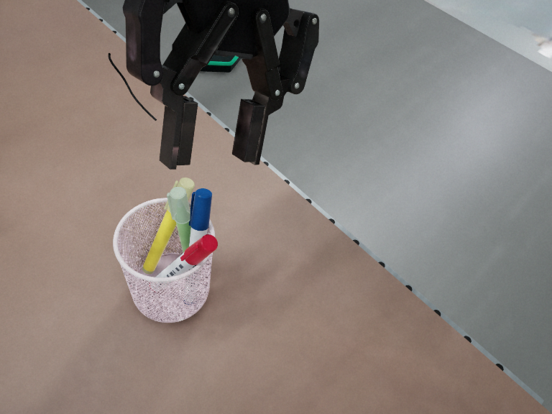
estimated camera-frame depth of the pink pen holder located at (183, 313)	475 millimeters
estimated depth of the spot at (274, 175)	604 millimeters
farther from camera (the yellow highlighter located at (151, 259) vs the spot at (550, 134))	the spot at (550, 134)
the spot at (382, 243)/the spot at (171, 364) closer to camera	the spot at (171, 364)
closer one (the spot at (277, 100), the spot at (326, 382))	the spot at (277, 100)
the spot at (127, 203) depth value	550 millimeters
